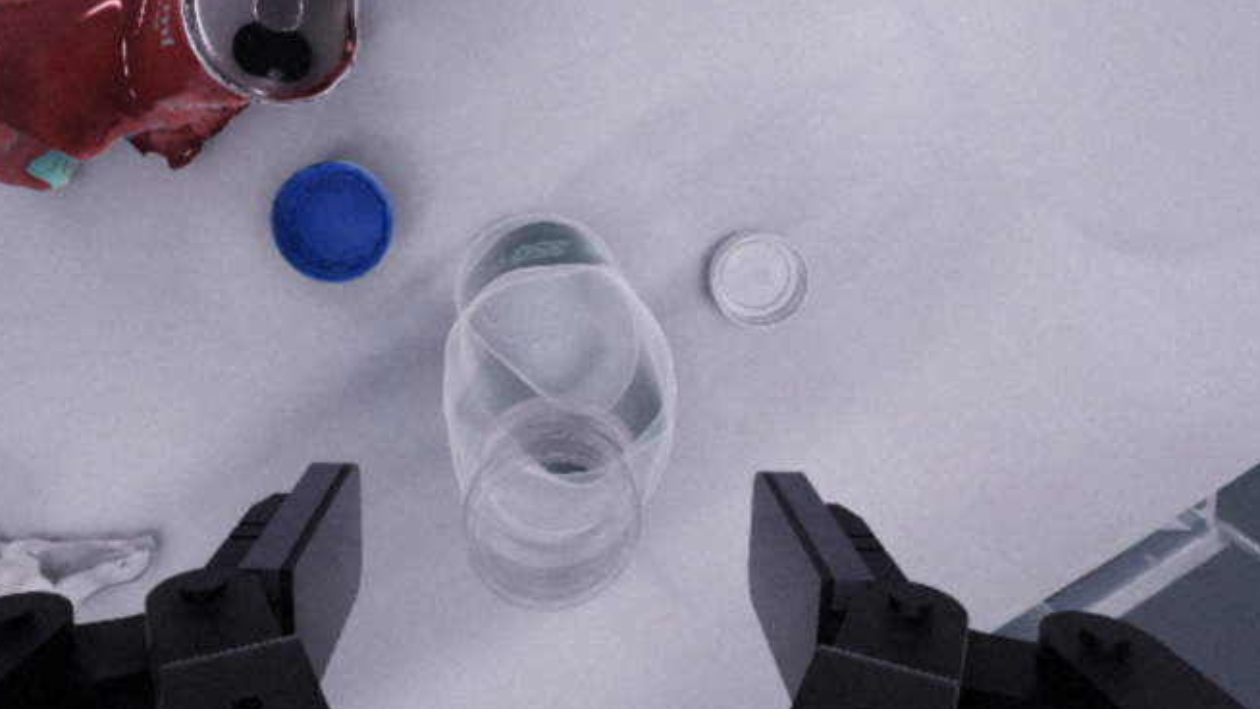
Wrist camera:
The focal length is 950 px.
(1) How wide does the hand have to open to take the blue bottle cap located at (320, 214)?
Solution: Something like 4 cm.
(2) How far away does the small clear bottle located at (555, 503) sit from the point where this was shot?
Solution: That's 22 cm.
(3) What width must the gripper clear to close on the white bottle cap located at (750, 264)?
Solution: Just about 3 cm.
